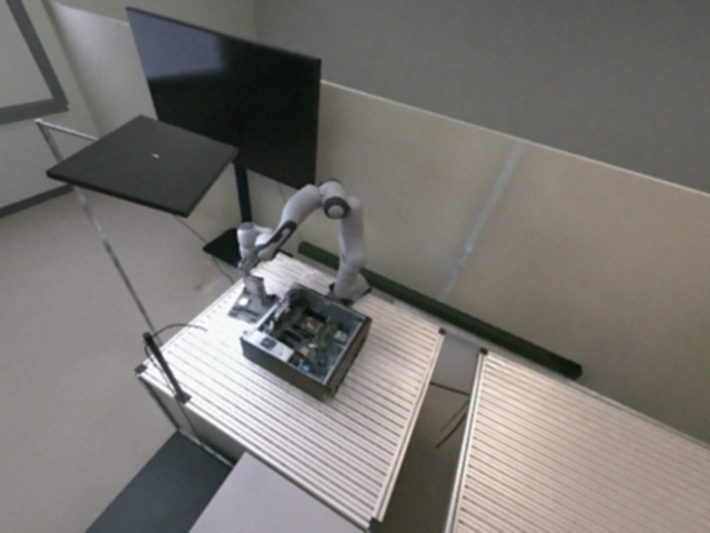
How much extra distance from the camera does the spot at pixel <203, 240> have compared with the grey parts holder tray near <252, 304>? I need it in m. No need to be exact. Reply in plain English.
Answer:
It's 1.5 metres farther away.
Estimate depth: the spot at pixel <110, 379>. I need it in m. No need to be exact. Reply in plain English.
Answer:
Approximately 2.1 metres.
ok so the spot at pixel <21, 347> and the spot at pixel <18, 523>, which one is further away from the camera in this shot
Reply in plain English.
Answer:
The more distant is the spot at pixel <21, 347>.
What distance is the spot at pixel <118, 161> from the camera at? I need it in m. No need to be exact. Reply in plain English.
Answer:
The spot at pixel <118, 161> sits about 1.1 metres away.
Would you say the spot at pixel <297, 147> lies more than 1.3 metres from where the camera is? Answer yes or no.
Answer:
Yes.
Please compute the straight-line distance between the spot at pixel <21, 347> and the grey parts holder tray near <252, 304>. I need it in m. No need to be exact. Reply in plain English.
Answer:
Somewhere around 1.9 metres.
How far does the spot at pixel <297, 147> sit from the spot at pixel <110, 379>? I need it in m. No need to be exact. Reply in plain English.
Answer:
Somewhere around 2.0 metres.
